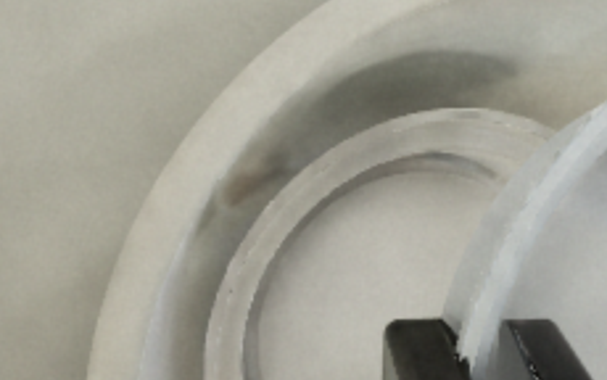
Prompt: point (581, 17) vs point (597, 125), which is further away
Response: point (581, 17)

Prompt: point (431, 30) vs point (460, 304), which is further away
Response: point (431, 30)

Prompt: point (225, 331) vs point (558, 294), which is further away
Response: point (225, 331)

